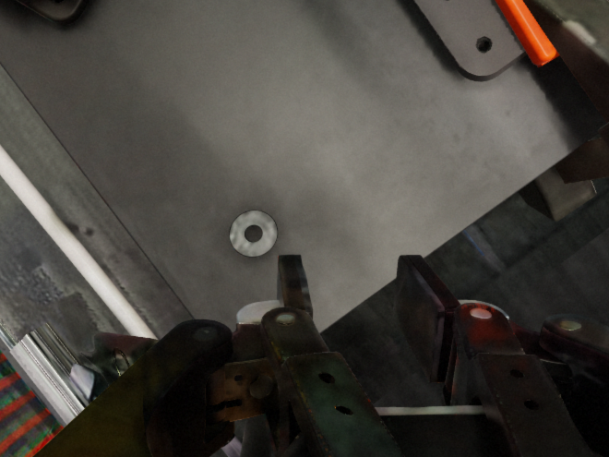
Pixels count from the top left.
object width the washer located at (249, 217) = 20 millimeters.
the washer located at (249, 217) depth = 231 millimeters.
